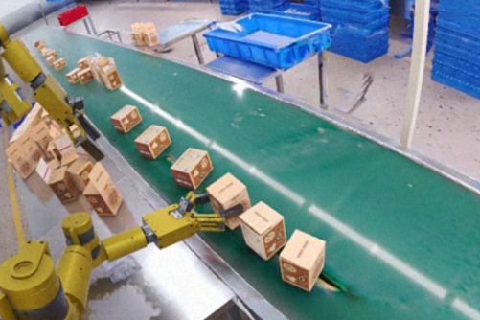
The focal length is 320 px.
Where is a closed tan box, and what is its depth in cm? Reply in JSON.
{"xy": [196, 163], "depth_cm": 94.1}
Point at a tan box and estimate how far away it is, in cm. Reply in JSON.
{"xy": [267, 242], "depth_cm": 69.9}
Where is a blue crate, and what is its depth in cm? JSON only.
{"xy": [241, 35], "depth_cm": 187.1}
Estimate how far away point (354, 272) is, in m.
0.67
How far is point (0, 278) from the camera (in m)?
0.27
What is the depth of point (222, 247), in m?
0.79
